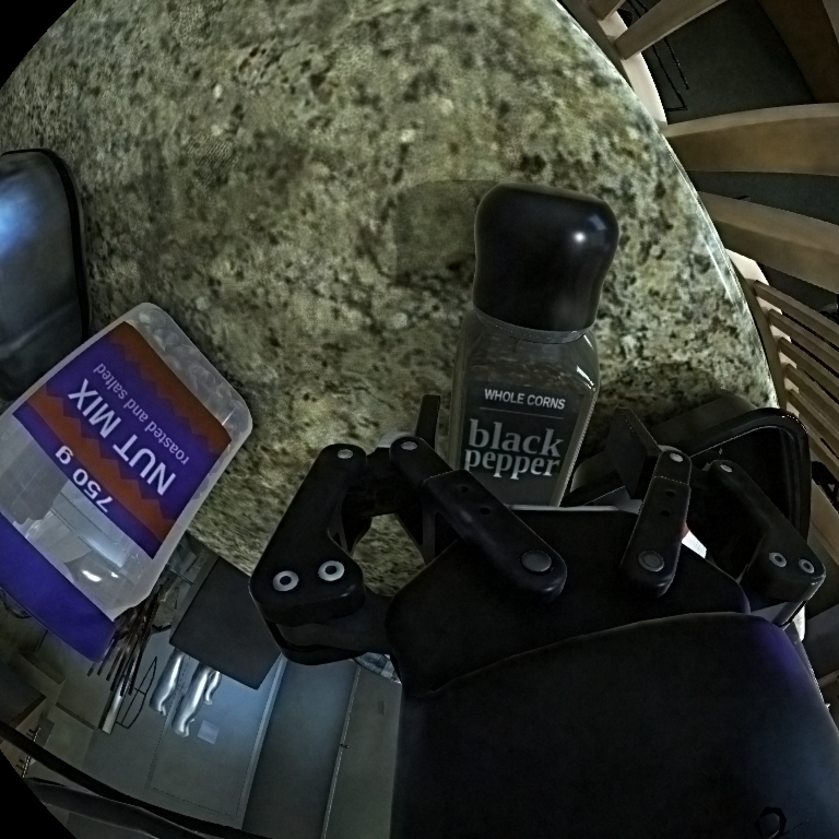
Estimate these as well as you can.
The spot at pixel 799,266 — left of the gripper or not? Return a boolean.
False
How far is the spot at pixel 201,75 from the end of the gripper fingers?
The straight-line distance between the gripper tips and the spot at pixel 201,75 is 9 in.
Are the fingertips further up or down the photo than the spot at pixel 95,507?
In the photo, the fingertips appear further up.
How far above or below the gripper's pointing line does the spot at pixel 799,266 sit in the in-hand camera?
Relative to where the jaws point in the wrist view, the spot at pixel 799,266 is 3 in up.
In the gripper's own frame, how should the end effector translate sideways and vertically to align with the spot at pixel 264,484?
To center the spot at pixel 264,484 on the tool axis, the gripper moves 7 in to the left and 3 in down.
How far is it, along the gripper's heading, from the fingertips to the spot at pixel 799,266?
For the fingertips to be even with the spot at pixel 799,266, the arm must advance 3 in.
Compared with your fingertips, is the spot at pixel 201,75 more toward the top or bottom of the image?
The spot at pixel 201,75 is nearer the top of the image than the fingertips.
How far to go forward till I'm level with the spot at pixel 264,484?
To be level with the spot at pixel 264,484, the gripper must still advance 2 in.
